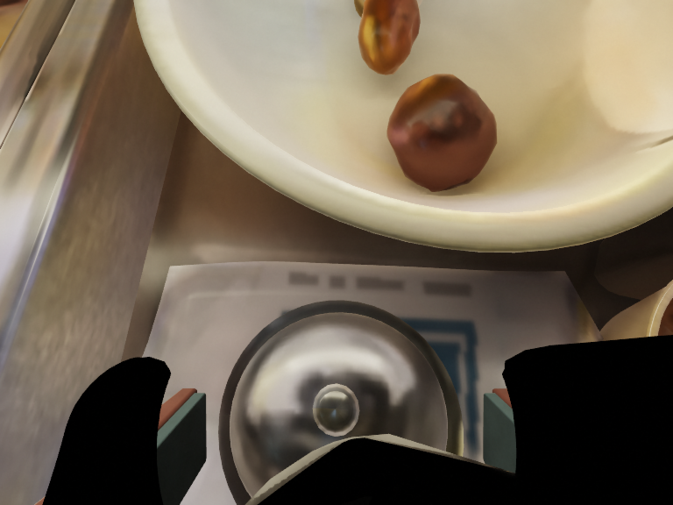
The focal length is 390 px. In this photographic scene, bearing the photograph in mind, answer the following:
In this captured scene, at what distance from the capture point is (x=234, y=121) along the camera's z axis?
0.423ft

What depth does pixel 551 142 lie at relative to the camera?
0.669 feet

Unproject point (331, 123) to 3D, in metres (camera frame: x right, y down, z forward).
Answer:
(-0.003, -0.070, 0.211)

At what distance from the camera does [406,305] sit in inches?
6.20

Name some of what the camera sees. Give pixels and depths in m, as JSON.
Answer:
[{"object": "brown sausage", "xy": [396, 23], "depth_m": 0.194}]

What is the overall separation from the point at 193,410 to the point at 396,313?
85mm

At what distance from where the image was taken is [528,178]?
0.631ft

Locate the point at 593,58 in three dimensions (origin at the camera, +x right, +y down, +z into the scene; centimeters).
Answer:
(14.0, -10.5, 21.0)

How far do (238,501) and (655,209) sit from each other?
0.165 metres

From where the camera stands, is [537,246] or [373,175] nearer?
[537,246]

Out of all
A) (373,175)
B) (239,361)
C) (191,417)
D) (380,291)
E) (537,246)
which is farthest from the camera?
(373,175)

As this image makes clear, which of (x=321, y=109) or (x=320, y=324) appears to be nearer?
(x=320, y=324)

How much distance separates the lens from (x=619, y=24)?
202 millimetres

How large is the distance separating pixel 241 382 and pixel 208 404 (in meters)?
0.028

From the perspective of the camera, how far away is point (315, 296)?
0.158 meters

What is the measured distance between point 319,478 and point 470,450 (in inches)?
5.42

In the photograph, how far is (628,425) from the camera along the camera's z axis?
0.015 m

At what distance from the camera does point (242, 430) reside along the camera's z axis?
0.370 feet
